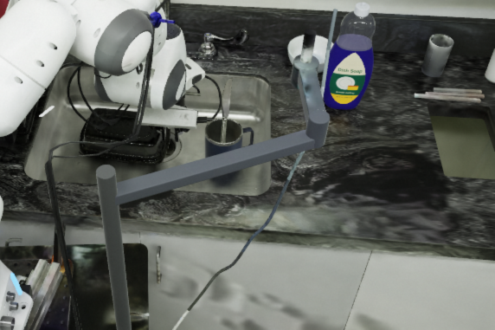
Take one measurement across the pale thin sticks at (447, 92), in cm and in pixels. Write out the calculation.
Physical size ≈ 13.4 cm
Endpoints: (425, 91), (484, 96)
Size in pixels = √((484 − 425)² + (96 − 91)²) = 59 px
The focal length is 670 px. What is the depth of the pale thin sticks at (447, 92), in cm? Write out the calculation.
Depth = focal length × physical size / size in pixels = 670 × 13.4 / 59 = 152.2 cm
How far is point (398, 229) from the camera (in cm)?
132.5
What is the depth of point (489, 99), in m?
1.589
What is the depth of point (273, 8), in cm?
168.3
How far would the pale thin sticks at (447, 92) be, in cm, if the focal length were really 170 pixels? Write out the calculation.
Depth = focal length × physical size / size in pixels = 170 × 13.4 / 59 = 38.6 cm
